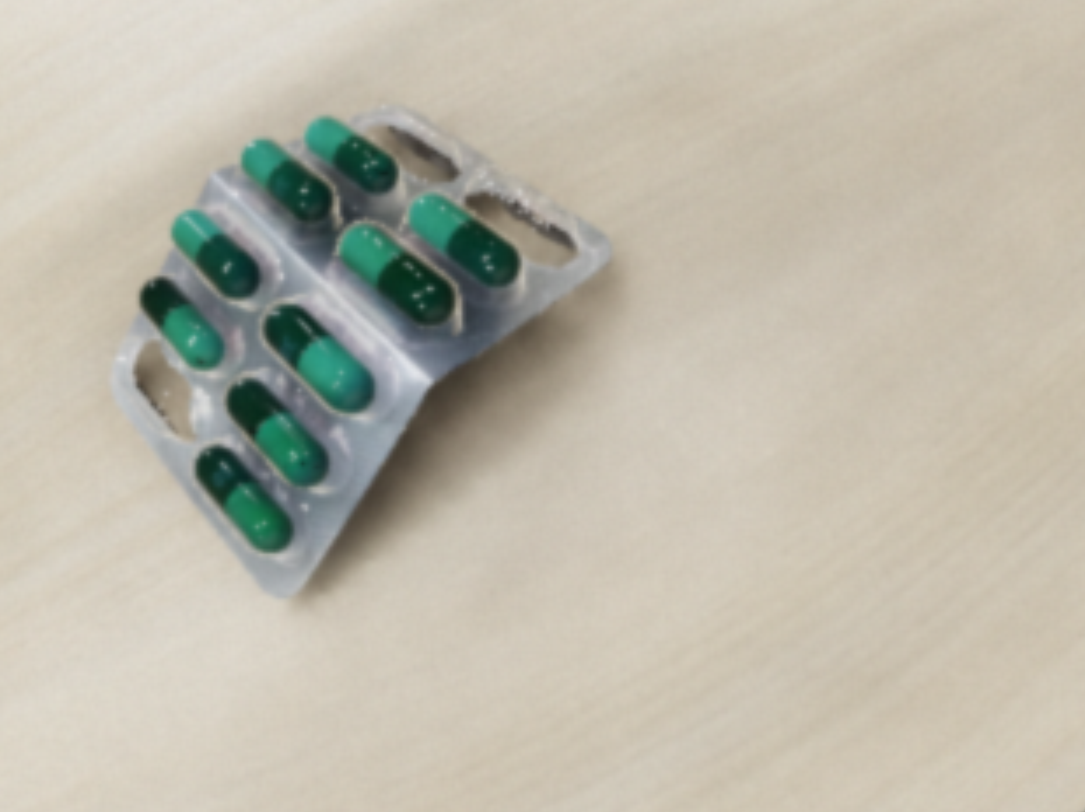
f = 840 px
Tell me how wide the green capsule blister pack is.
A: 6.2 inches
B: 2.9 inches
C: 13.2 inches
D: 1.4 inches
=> B
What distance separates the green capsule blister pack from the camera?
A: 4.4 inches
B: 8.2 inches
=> A
